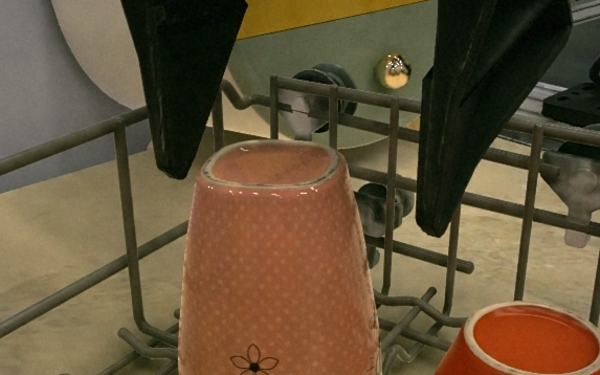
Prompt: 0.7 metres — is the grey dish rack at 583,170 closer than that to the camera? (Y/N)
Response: Y

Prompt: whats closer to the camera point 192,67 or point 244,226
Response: point 244,226

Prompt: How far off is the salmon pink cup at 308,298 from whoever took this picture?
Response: 0.244 metres

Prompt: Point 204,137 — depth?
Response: 0.576 metres

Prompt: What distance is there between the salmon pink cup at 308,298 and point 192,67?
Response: 0.093 metres

